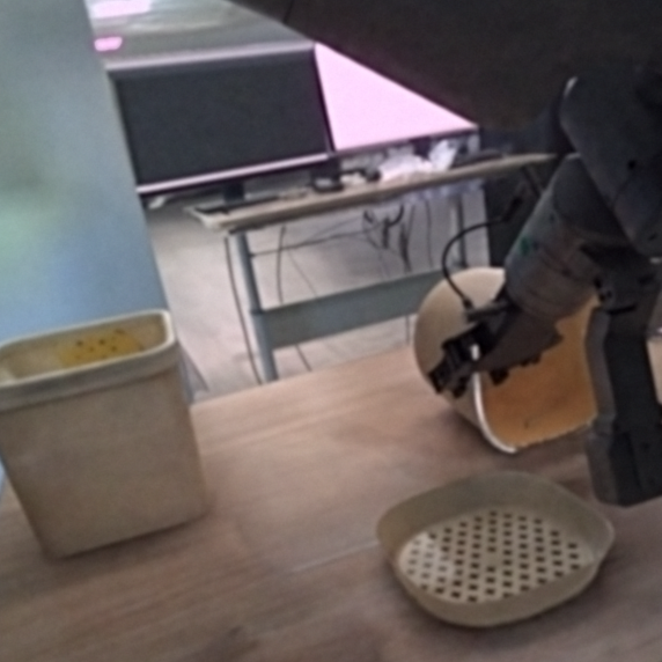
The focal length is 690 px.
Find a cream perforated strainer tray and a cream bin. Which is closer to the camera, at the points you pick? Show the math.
Cream perforated strainer tray: at (439, 556), depth ≈ 46.4 cm
Cream bin: at (74, 506), depth ≈ 53.6 cm
Comparison: 46.4 < 53.6
Closer to the camera: cream perforated strainer tray
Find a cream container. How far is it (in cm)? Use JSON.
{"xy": [117, 411], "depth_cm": 51.4}
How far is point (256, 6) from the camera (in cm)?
25.8
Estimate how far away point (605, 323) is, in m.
0.361
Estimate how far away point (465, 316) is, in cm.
43.0
